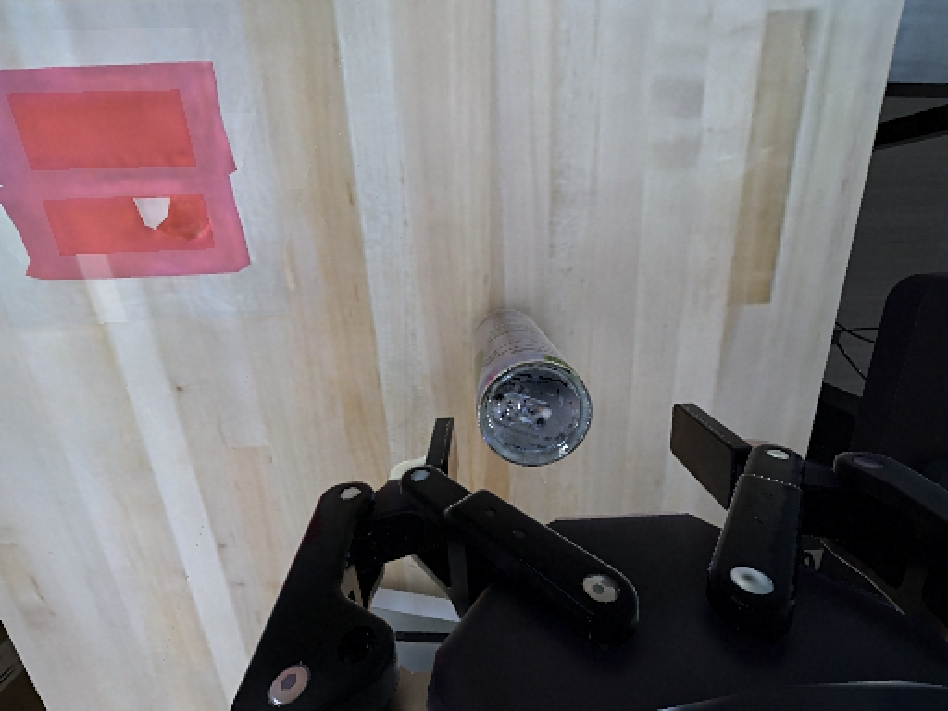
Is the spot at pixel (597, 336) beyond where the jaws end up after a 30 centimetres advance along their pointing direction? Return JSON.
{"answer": false}
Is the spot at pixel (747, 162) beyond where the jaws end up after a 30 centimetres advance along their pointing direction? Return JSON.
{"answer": false}
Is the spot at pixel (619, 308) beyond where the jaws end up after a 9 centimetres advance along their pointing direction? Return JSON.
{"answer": true}
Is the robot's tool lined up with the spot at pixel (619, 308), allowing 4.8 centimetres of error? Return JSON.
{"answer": false}
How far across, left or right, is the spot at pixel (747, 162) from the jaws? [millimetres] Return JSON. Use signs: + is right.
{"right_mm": 154}
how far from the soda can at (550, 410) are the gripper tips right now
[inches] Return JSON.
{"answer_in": 0.3}
